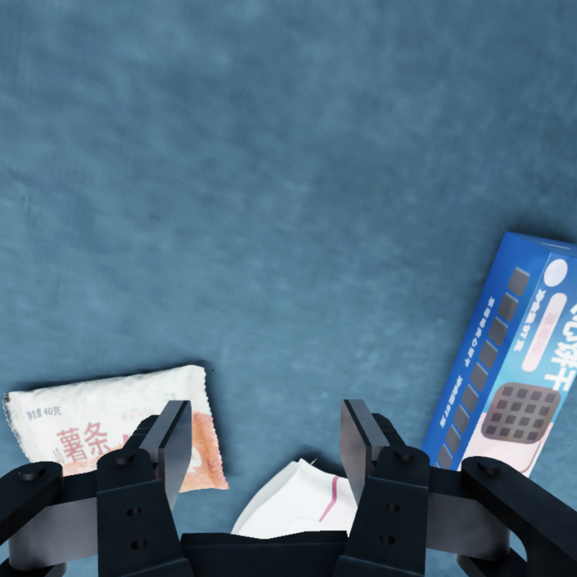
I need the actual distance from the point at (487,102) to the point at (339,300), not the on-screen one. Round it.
15 cm.
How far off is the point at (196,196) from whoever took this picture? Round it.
26 cm.
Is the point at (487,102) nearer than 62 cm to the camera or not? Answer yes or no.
Yes.
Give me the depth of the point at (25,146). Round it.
24 cm.
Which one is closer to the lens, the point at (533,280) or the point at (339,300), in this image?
The point at (533,280).
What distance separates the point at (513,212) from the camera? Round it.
28 cm.
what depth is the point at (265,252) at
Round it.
28 cm.
